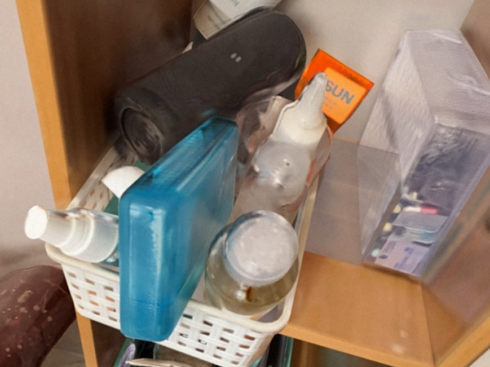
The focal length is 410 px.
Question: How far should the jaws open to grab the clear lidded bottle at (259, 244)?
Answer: 40 mm

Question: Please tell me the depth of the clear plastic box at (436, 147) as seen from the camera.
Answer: 258 mm

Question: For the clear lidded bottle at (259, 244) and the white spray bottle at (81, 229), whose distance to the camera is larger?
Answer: the white spray bottle

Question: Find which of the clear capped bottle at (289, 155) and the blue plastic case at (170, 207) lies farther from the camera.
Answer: the clear capped bottle

